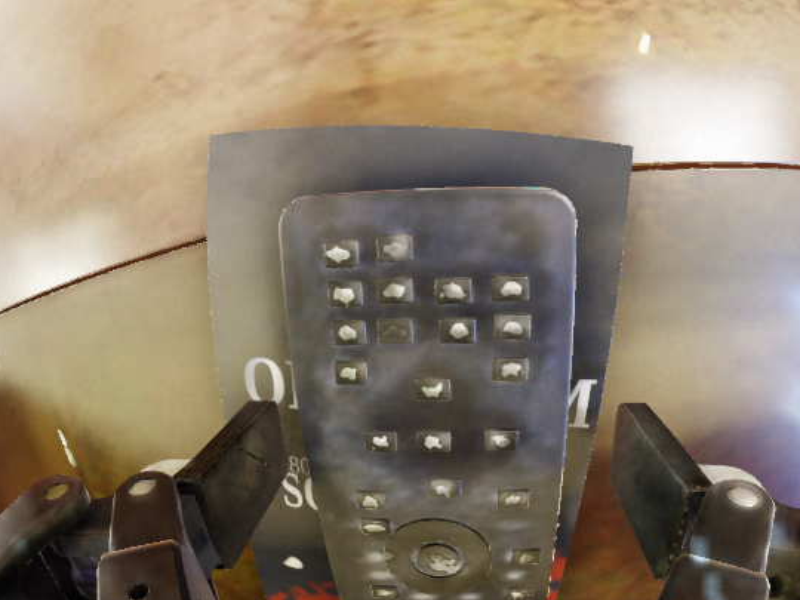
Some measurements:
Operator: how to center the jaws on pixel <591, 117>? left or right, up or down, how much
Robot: 2 inches right and 3 inches up, roughly.
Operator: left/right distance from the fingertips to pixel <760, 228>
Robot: Probably 4 inches right.
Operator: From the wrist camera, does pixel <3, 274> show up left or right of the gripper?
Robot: Left, I think.
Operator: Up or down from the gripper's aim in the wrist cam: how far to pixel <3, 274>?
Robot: That's 2 inches up, gripper frame.
